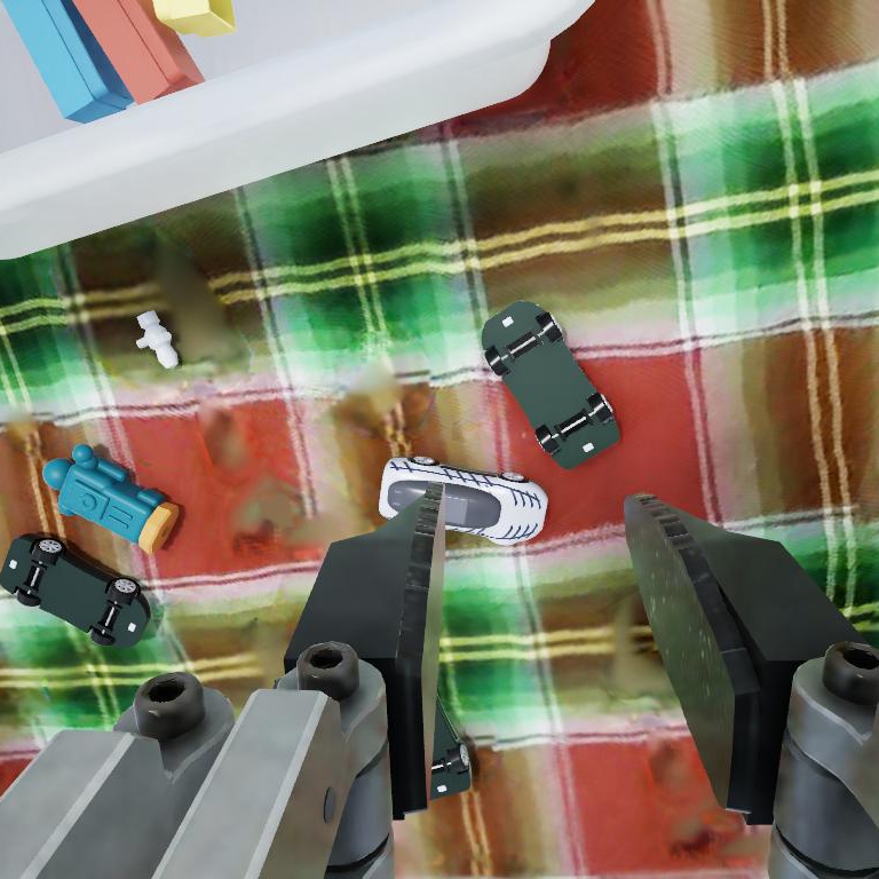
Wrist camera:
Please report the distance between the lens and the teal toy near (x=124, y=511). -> 29.9 cm.
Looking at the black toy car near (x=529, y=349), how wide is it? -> 2.5 cm.
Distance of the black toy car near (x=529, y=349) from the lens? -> 26.8 cm.
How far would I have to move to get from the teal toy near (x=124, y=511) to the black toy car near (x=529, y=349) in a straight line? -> 17.2 cm.
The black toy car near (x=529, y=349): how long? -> 6.2 cm.
